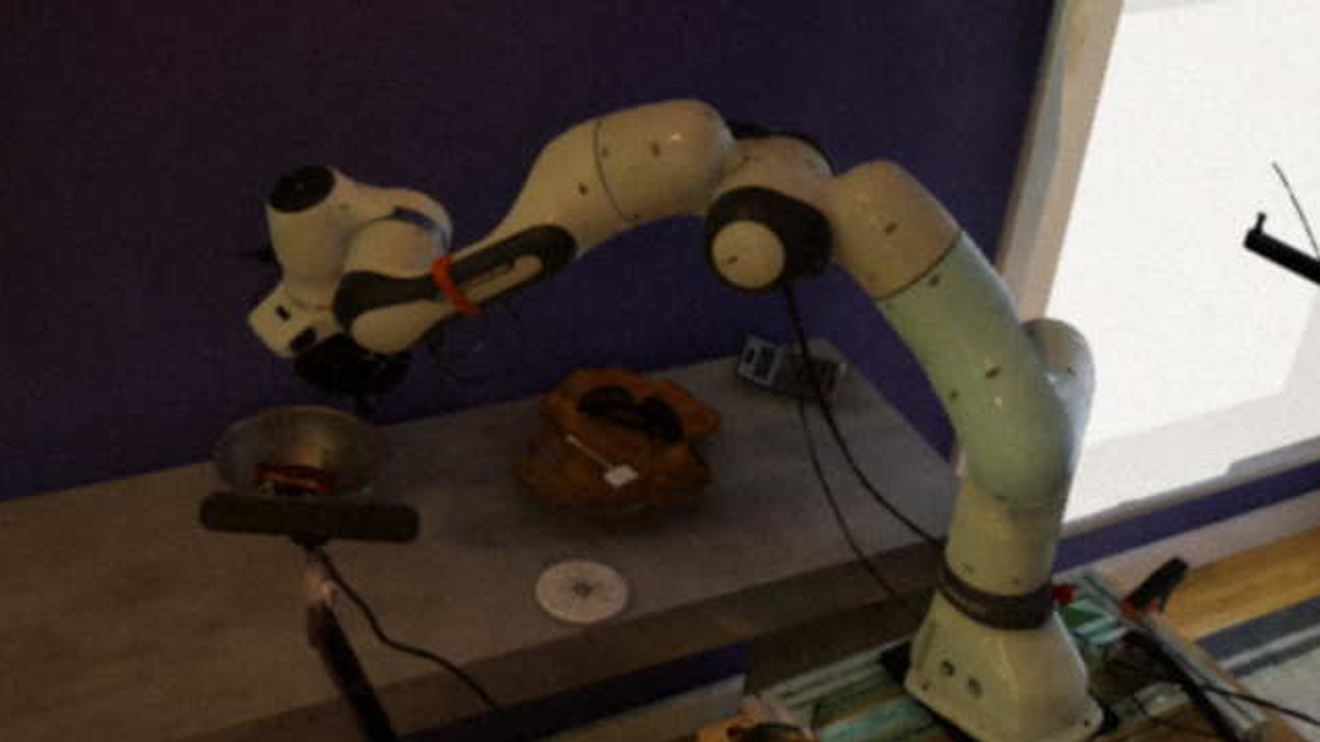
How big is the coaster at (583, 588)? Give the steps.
Real span ≈ 10.4 cm
Opposite edges: (537, 591), (627, 591)
Span in the image = 627 - 537 = 90 px
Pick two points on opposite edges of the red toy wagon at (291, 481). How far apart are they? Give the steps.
Real span ≈ 9.2 cm
Opposite edges: (258, 488), (336, 473)
Span in the image = √((336 - 258)² + (488 - 473)²) = 79 px
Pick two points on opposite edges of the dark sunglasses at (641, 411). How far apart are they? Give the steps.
Real span ≈ 12.5 cm
Opposite edges: (586, 393), (681, 425)
Span in the image = √((681 - 586)² + (425 - 393)²) = 100 px
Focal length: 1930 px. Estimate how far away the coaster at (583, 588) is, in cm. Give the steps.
Distance from the camera = focal length × real span / span in the image = 1930 × 10.4 / 90 = 223.0 cm
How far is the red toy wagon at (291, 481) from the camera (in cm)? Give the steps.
Distance from the camera = focal length × real span / span in the image = 1930 × 9.2 / 79 = 224.8 cm
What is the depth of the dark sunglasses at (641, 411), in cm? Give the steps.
Distance from the camera = focal length × real span / span in the image = 1930 × 12.5 / 100 = 241.2 cm
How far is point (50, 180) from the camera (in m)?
2.038
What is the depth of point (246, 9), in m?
2.044
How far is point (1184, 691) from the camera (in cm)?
205.1
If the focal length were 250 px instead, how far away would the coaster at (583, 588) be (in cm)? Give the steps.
Distance from the camera = focal length × real span / span in the image = 250 × 10.4 / 90 = 28.9 cm
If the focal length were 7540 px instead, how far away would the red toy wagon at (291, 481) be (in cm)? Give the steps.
Distance from the camera = focal length × real span / span in the image = 7540 × 9.2 / 79 = 878.1 cm
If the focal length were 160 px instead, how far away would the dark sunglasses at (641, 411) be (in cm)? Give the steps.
Distance from the camera = focal length × real span / span in the image = 160 × 12.5 / 100 = 20.0 cm
